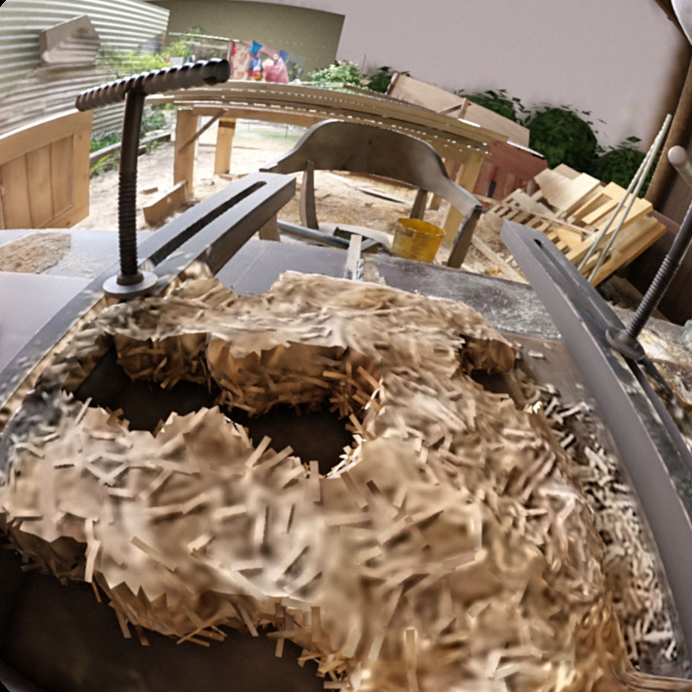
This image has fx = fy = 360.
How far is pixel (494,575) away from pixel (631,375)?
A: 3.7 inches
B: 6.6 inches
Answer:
B
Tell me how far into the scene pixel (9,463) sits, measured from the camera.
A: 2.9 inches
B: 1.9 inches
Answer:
A
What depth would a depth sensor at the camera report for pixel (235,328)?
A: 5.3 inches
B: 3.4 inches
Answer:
A
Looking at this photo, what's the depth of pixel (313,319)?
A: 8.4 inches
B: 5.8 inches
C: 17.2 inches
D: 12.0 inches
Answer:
B
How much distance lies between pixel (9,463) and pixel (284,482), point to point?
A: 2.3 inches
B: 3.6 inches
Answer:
B
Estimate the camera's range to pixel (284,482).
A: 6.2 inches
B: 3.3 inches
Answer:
B
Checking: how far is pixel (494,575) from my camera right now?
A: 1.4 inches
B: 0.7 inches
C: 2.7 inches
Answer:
C
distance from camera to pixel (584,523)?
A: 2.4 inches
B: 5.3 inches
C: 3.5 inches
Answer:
C
